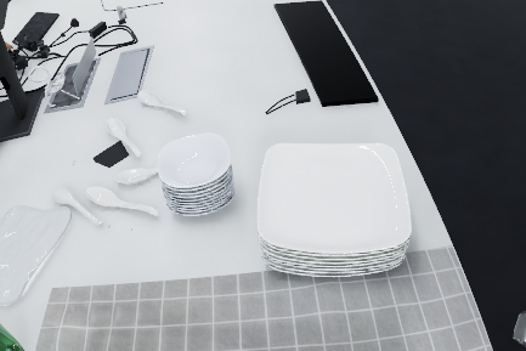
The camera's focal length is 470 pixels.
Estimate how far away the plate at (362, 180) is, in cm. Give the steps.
Actual span ≈ 23.8 cm
Opposite edges: (257, 198), (408, 198)
Apparent span = 408 − 257 = 151 px
Depth = focal length × actual span / apparent span = 470 × 23.8 / 151 = 74.1 cm
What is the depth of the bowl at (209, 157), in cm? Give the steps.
Actual span ≈ 12.6 cm
Opposite edges: (157, 169), (230, 152)
Apparent span = √((230 − 157)² + (169 − 152)²) = 75 px
Depth = focal length × actual span / apparent span = 470 × 12.6 / 75 = 79.0 cm
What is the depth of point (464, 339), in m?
0.561
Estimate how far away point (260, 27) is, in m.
1.358
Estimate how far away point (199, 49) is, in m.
1.298
